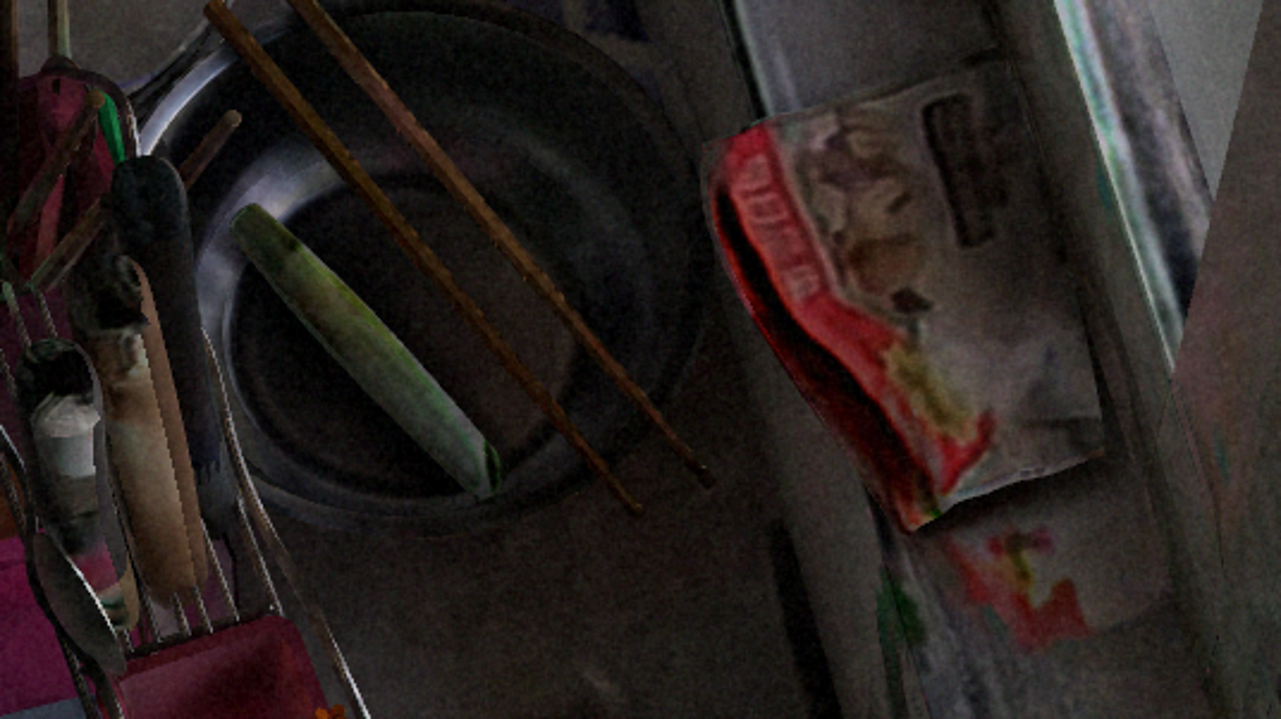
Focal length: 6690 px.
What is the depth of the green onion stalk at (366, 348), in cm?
240.1
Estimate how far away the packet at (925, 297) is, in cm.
214.3
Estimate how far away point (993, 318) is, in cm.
213.2
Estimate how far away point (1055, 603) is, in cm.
210.3
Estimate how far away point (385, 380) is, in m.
2.268
